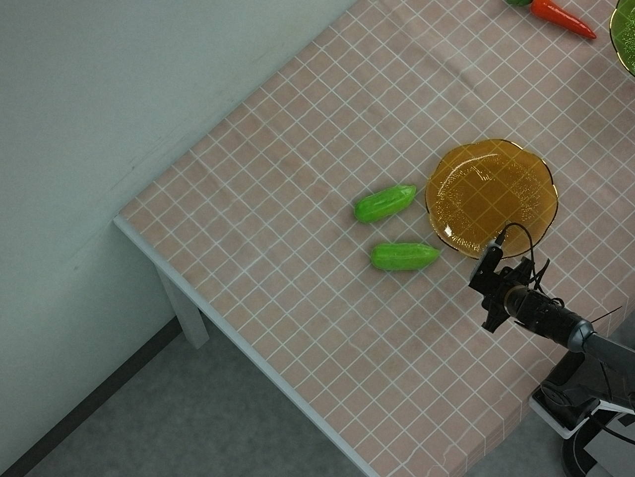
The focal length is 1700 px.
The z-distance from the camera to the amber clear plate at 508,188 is 3.25 metres.
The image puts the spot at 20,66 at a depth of 2.64 metres.
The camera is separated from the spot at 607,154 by 3.26 metres.
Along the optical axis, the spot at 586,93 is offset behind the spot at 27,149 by 0.47 metres.
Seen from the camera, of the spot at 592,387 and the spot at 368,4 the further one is the spot at 368,4.
